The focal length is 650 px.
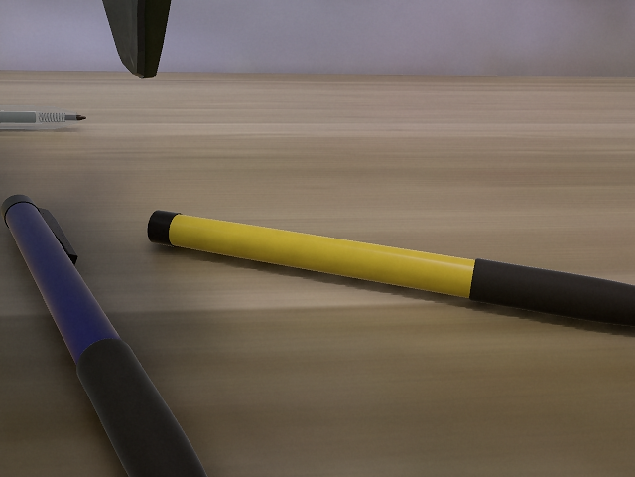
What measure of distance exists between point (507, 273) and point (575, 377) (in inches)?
1.20

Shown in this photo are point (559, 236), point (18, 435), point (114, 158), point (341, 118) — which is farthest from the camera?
point (341, 118)

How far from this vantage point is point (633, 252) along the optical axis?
0.20m

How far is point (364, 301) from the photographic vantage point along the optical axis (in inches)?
6.41

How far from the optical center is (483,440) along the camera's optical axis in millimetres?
118

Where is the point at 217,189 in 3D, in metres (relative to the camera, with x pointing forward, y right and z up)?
(0.233, -0.036, 0.018)

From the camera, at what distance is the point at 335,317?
15.6cm

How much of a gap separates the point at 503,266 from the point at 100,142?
19.3cm

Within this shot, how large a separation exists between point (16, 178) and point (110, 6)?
116 mm

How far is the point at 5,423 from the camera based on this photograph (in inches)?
4.65

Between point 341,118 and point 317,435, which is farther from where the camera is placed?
point 341,118

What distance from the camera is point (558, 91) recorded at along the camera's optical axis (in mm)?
417

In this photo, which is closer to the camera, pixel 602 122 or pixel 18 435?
pixel 18 435

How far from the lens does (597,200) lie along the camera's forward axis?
0.773 feet

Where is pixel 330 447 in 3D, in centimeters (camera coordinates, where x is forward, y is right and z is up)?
(11.5, 0.2, -3.7)

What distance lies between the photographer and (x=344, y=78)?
43.7 cm

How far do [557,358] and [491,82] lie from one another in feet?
1.08
